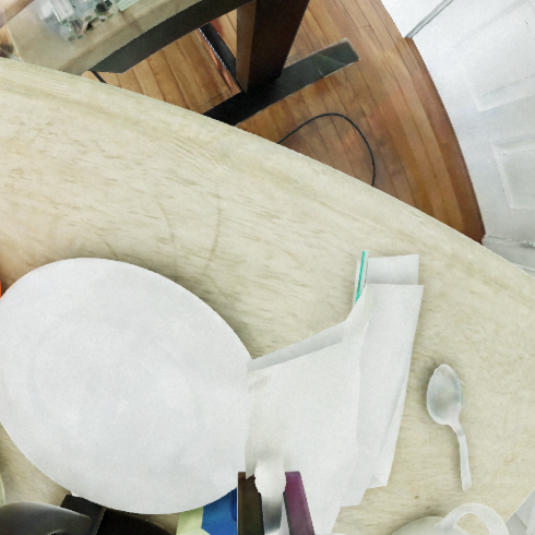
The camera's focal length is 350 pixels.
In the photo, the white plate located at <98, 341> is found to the left of the gripper.
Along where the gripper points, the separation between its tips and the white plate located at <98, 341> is 0.08 meters.
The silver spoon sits 0.15 meters from the gripper's fingertips.
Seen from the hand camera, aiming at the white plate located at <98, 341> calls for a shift up.
